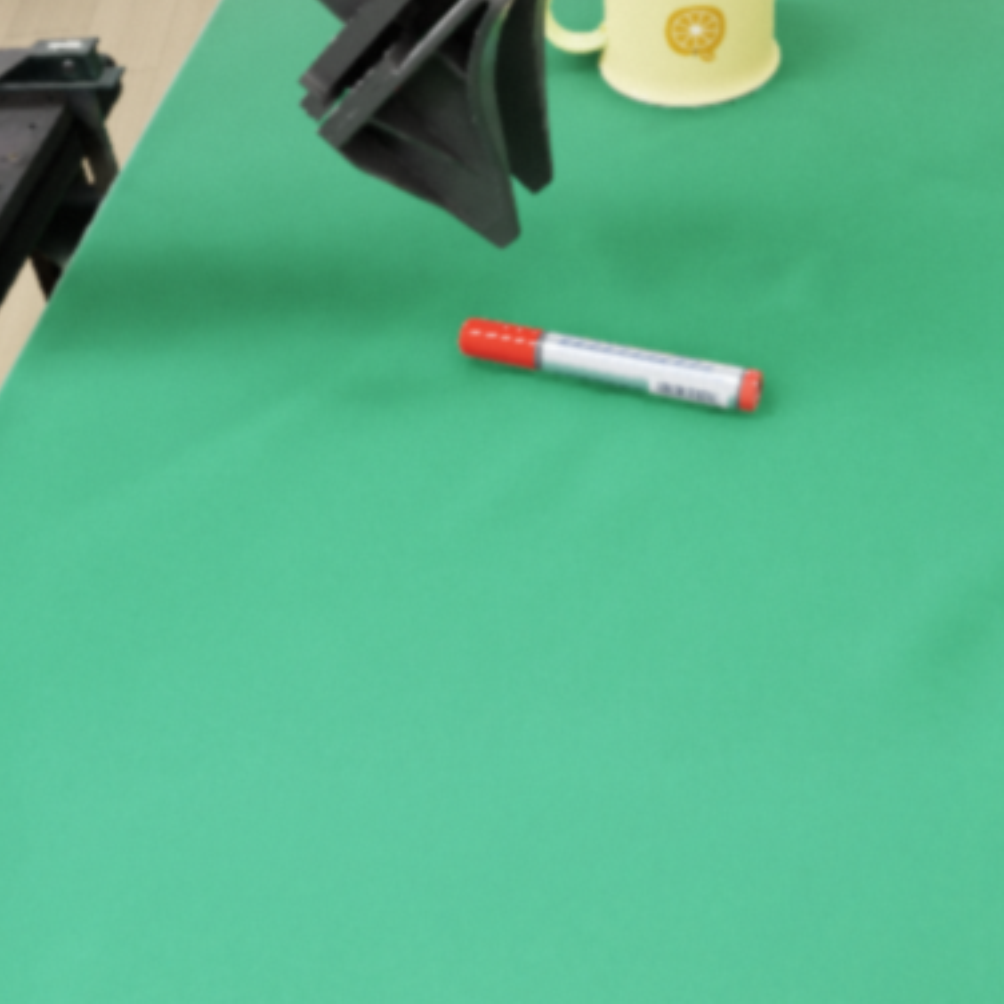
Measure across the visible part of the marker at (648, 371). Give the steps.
Physical span ≈ 9.5 cm
Edges: (534, 350), (760, 392)
Apparent span = √((760 − 534)² + (392 − 350)²) = 230 px
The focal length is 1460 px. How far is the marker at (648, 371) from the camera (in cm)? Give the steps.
Depth = focal length × physical span ÷ apparent span = 1460 × 9.5 ÷ 230 = 60.3 cm
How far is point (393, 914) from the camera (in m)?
0.451
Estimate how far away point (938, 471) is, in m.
0.554
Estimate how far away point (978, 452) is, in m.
0.558
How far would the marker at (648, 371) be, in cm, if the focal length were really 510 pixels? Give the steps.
Depth = focal length × physical span ÷ apparent span = 510 × 9.5 ÷ 230 = 21.1 cm
